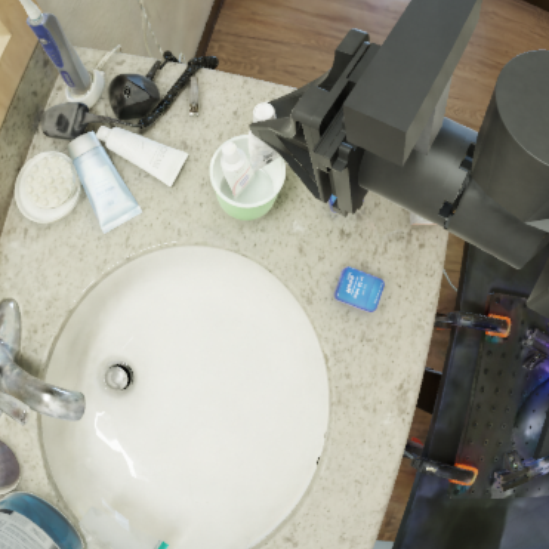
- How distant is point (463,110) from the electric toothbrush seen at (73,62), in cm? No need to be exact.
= 144
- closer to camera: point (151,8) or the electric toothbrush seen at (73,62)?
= electric toothbrush seen at (73,62)
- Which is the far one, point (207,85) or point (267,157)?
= point (207,85)
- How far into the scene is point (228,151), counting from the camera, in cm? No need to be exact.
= 43
